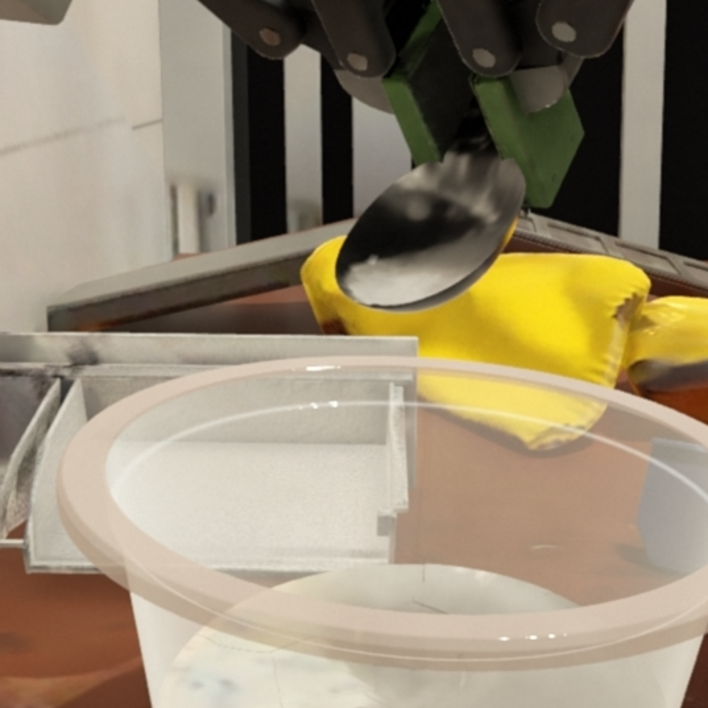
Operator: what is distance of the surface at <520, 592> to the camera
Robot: Roughly 13.6 inches from the viewpoint.
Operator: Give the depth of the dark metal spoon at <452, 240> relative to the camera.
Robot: It's 12.0 inches away.
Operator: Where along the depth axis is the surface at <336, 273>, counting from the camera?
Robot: That's 11.7 inches.
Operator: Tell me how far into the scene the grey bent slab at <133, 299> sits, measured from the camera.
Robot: About 29.7 inches from the camera.
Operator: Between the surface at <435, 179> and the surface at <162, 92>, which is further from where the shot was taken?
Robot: The surface at <162, 92> is further away.
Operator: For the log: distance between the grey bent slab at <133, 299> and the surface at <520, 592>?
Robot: ~17.4 inches
